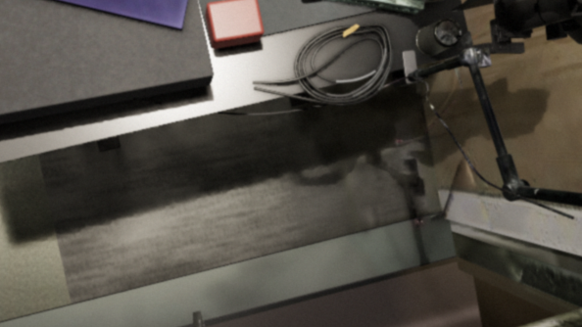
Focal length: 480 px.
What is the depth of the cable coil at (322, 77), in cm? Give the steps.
True span ≈ 14.5 cm
Opposite edges: (321, 32), (324, 103)
Span in pixels = √((324 - 321)² + (103 - 32)²) = 71 px
Depth = focal length · true span / span in pixels = 480 · 14.5 / 71 = 98.0 cm
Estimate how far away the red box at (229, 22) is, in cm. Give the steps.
True span ≈ 10.0 cm
Opposite edges: (207, 26), (261, 17)
Span in pixels = √((261 - 207)² + (26 - 17)²) = 55 px
Depth = focal length · true span / span in pixels = 480 · 10.0 / 55 = 87.3 cm
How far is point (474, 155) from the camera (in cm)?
171.7
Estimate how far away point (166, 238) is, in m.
1.820
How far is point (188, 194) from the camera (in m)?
1.833
